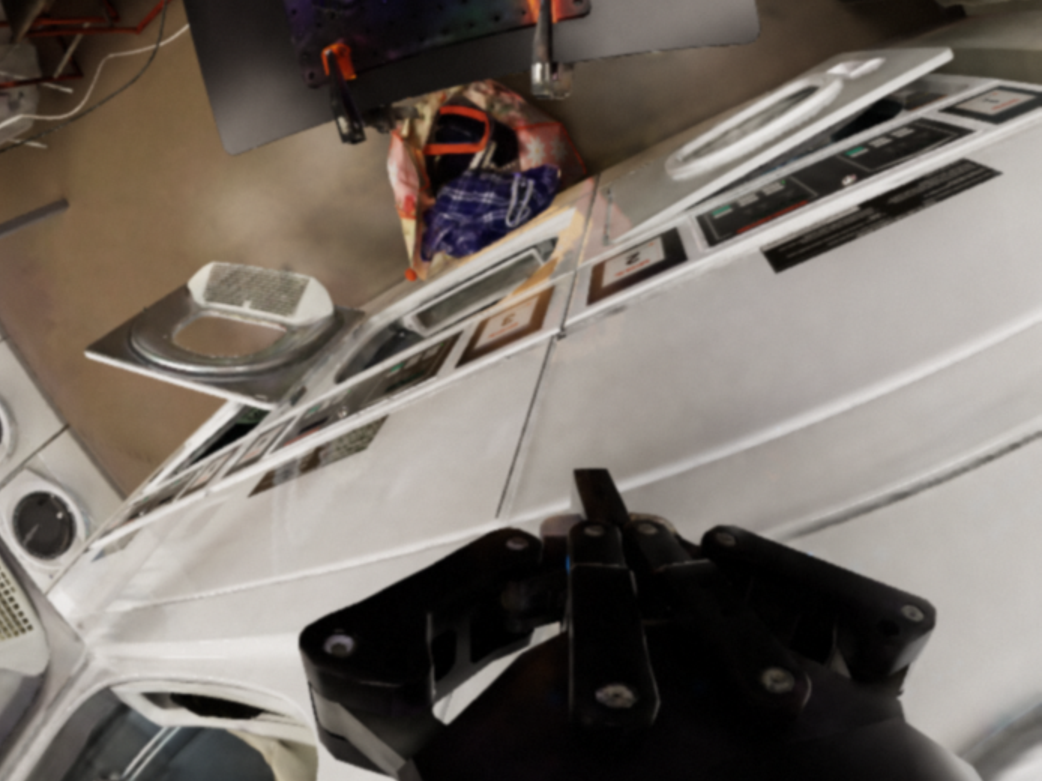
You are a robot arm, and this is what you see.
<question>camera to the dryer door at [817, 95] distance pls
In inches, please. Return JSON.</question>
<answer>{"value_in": 24}</answer>
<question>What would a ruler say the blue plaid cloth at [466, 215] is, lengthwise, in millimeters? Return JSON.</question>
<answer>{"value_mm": 391}</answer>
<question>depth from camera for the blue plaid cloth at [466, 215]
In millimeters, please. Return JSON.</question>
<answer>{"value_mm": 1302}</answer>
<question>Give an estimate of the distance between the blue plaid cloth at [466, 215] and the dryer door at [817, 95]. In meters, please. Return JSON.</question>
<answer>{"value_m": 0.85}</answer>
